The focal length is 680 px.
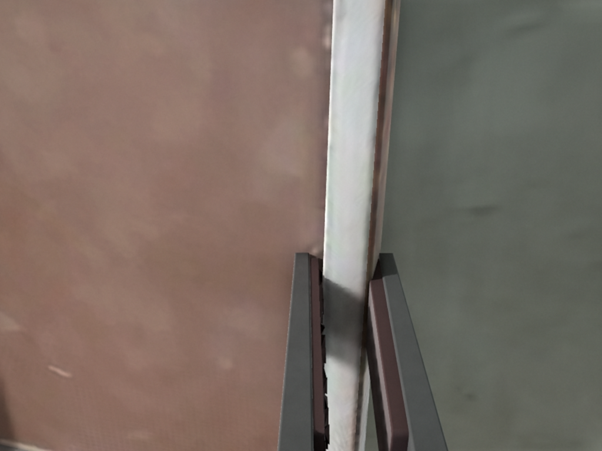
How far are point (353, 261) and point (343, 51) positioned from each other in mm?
47

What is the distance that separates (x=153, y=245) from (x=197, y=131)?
0.117ft

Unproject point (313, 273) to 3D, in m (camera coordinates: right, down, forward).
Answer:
(0.003, 0.011, 0.157)

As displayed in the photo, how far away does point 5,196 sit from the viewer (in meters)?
0.18

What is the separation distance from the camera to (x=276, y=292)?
0.563 feet

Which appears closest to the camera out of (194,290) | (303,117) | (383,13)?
(383,13)

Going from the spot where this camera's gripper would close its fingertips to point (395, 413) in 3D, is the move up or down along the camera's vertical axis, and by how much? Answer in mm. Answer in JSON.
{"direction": "down", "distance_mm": 18}

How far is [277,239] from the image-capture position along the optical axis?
16.4 cm

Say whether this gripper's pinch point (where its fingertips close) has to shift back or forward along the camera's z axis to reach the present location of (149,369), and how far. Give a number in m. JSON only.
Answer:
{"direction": "forward", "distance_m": 0.028}

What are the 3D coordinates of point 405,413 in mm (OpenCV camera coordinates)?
(19, 34, 121)

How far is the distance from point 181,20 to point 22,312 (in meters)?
0.10

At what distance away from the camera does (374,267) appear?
0.513ft

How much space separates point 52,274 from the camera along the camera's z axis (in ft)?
0.62

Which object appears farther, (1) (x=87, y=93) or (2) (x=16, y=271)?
(2) (x=16, y=271)

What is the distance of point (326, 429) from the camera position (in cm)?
12.1

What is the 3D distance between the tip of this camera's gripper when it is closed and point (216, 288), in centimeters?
3.3

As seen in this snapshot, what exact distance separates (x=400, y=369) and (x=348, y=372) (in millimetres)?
41

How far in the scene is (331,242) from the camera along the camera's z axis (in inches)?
5.99

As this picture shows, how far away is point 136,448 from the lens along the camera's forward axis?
8.46 inches

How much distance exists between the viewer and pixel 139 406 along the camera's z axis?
0.20 m

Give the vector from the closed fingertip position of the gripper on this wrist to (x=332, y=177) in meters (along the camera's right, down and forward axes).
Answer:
(-0.004, -0.026, -0.024)

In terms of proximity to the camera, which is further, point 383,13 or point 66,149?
point 66,149

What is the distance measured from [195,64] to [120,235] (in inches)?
2.06

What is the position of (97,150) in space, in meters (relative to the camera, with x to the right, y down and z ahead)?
(-0.049, -0.018, 0.165)

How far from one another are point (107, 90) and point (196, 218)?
0.04 metres

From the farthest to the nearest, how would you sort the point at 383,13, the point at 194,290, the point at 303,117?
1. the point at 194,290
2. the point at 303,117
3. the point at 383,13

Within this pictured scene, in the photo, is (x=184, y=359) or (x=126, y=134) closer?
(x=126, y=134)
